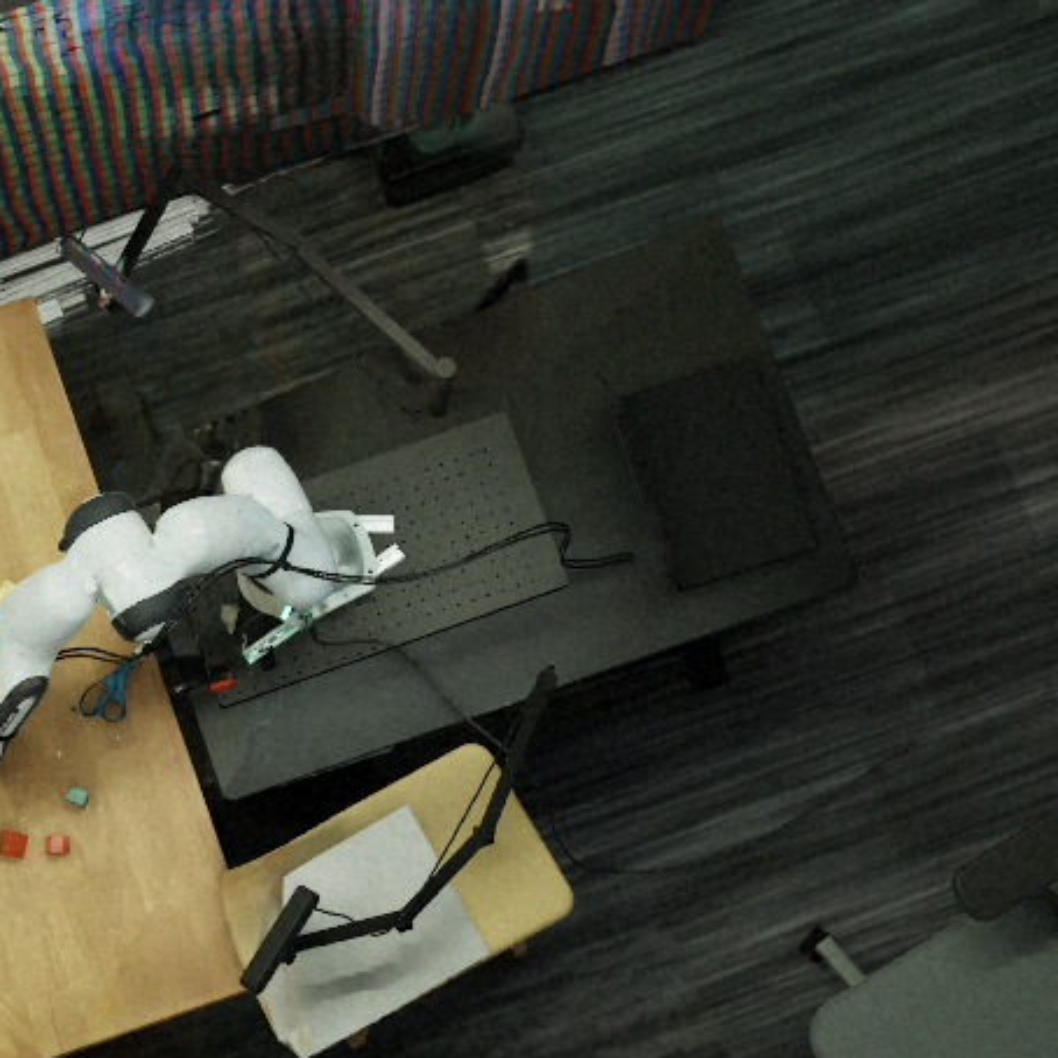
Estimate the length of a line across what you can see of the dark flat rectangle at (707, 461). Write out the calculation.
Actual size ≈ 34.1 cm
Edge pixels: (679, 377), (745, 571)
Size in the image = √((745 − 679)² + (571 − 377)²) = 205 px
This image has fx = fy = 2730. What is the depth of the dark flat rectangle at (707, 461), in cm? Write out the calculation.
Depth = focal length × actual size ÷ size in the image = 2730 × 34.1 ÷ 205 = 454.1 cm
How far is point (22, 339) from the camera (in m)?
4.52
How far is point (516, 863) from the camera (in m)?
4.37
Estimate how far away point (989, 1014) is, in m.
4.53
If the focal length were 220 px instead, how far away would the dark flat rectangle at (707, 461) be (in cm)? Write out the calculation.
Depth = focal length × actual size ÷ size in the image = 220 × 34.1 ÷ 205 = 36.6 cm
